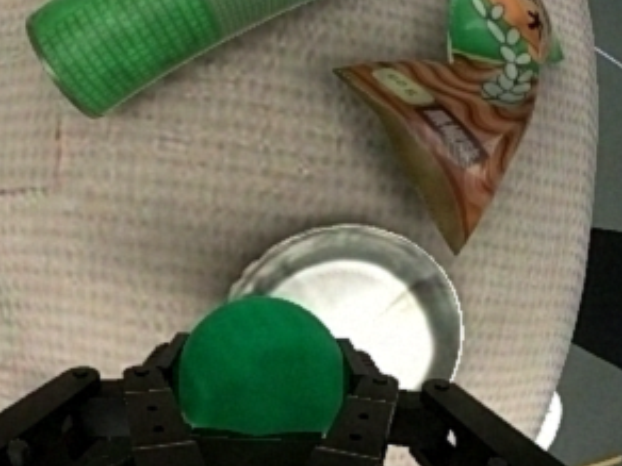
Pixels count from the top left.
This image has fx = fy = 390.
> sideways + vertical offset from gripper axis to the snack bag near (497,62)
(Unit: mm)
112mm right, 134mm up
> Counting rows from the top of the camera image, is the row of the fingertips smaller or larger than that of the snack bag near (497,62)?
larger
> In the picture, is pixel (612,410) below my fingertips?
yes
